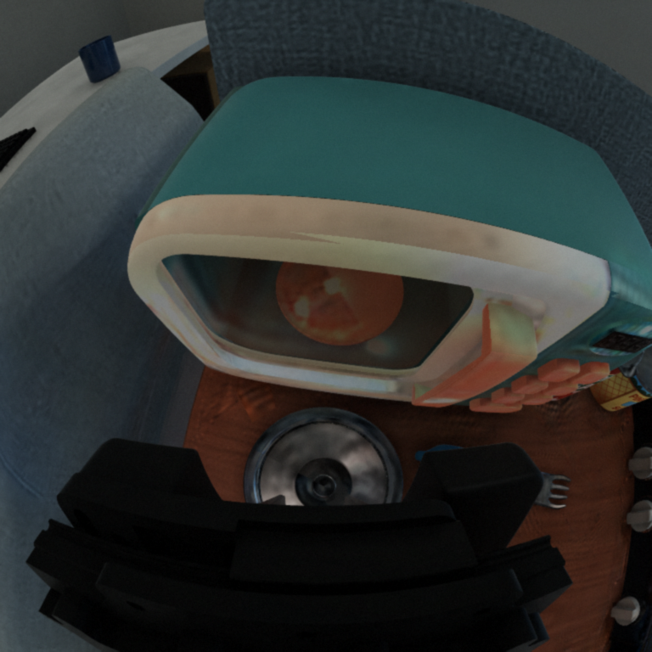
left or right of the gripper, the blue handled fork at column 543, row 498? Right.
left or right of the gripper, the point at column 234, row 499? Left.
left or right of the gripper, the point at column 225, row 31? Left.
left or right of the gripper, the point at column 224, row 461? Left.
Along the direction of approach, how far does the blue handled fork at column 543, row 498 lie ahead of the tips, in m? Approximately 0.011 metres.
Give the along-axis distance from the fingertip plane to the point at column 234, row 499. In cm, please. Approximately 2.5 centimetres.
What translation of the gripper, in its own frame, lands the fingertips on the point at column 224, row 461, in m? Left: 0.059 metres, then down: 0.013 metres, then forward: 0.042 metres.
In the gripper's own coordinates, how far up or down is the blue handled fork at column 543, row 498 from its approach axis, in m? Down: 0.045 metres.
